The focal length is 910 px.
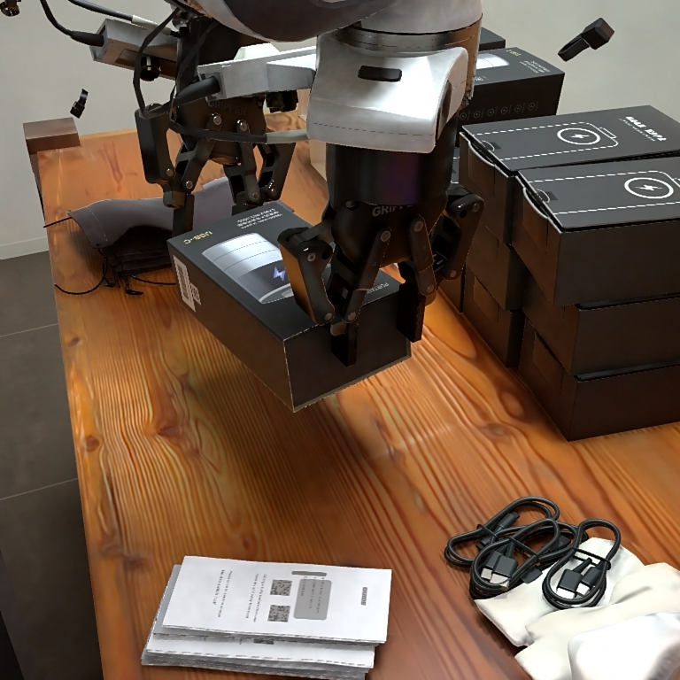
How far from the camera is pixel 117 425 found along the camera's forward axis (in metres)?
0.738

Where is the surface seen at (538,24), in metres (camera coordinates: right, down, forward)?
(0.454, -0.721, 2.080)

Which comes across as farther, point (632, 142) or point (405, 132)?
point (632, 142)

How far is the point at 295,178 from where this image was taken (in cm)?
114.7

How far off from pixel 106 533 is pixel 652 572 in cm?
36.6

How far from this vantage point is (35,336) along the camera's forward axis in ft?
7.181

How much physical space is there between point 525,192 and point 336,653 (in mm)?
350

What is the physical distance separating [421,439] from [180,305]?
1.001 feet

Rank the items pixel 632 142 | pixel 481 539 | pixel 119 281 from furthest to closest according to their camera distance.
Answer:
pixel 119 281
pixel 632 142
pixel 481 539

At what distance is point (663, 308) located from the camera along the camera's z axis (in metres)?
0.660

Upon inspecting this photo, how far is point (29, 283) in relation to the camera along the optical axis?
94.77 inches

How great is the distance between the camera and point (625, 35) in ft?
6.604

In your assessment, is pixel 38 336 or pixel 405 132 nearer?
pixel 405 132

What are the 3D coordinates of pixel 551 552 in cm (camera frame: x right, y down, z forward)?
(13.8, 13.9, 59.6)

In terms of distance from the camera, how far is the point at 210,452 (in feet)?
2.322

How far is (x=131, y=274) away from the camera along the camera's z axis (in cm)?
94.2

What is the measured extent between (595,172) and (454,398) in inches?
8.37
